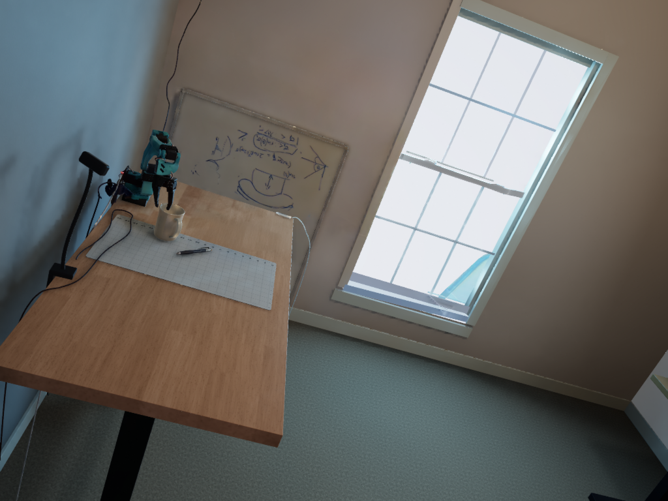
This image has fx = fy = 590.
> From the camera, how far is the spot at 435,449, in m? Answer in a sentence.
The spot at 435,449 sits about 2.84 m away.
> I want to know how far the white mug located at 172,219 is from the spot at 71,297. (Unit: m) Tell me briefly.
Best guess: 0.45 m.
> Could you work out the distance between the spot at 435,449 and the grey cutting mat located at 147,258, in m? Tell me briefly.
Just about 1.79 m.
> Between the spot at 250,431 and the grey cutting mat located at 147,258, which is further from where the shot was taken? Answer in a sentence.
The grey cutting mat located at 147,258 is further away.
> Taking depth into account, what's the distance between the spot at 58,73 and the spot at 141,83, in m? Tell me briefly.
About 1.01 m apart.
